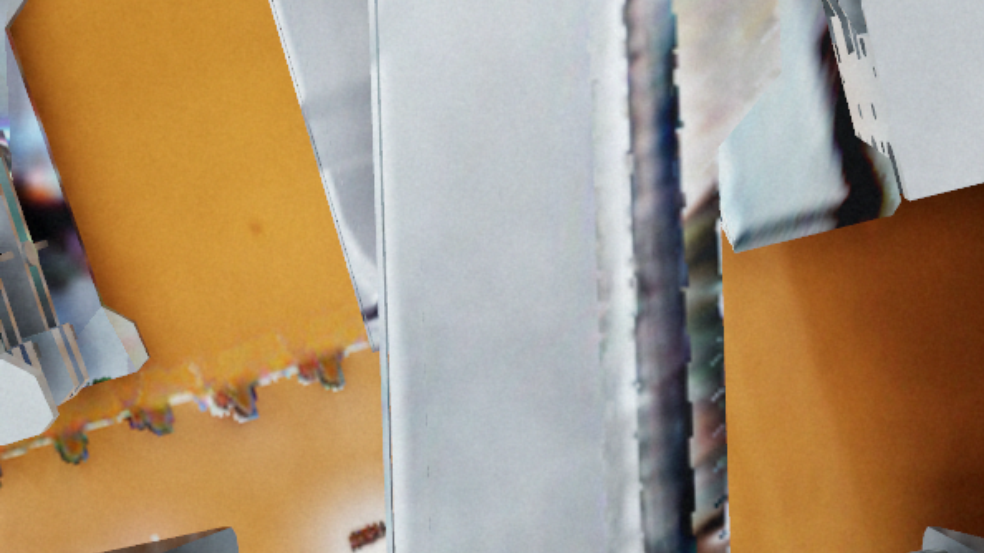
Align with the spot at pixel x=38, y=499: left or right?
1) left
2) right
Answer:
1
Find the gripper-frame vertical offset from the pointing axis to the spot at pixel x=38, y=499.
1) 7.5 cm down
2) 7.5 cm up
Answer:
1
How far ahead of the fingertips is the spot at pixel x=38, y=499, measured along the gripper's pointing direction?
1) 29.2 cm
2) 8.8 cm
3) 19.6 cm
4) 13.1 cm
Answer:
1
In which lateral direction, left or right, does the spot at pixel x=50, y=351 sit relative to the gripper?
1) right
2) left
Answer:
2
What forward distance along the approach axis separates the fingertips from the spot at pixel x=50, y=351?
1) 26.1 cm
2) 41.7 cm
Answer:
1
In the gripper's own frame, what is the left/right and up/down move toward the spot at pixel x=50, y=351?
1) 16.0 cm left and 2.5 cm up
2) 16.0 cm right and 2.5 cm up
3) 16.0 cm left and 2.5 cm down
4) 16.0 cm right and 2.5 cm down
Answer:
3
